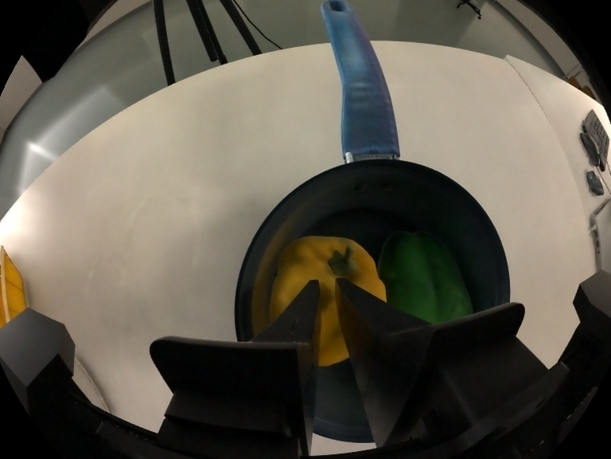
<question>If I want the fingers aimed exactly at point x=53, y=275, how do I shift them without going forward?
A: 15.2in to the left and 2.4in up
B: 15.2in to the left and 2.4in down
C: 15.2in to the right and 2.4in up
D: 15.2in to the right and 2.4in down</question>
<answer>B</answer>
<question>If I want the fingers aimed exactly at point x=473, y=85, how do I shift them without going forward?
A: 10.1in to the left and 8.2in down
B: 10.1in to the left and 8.2in up
C: 10.1in to the right and 8.2in up
D: 10.1in to the right and 8.2in down</question>
<answer>C</answer>
<question>If I want the fingers aimed exactly at point x=282, y=202, how do I shift them without going forward?
A: 0.9in to the right and 1.5in up
B: 0.9in to the left and 1.5in up
C: 0.9in to the right and 1.5in down
D: 0.9in to the left and 1.5in down</question>
<answer>B</answer>
<question>distance camera point x=282, y=202
A: 4.6in
B: 19.8in
C: 9.5in
D: 2.2in</question>
<answer>A</answer>
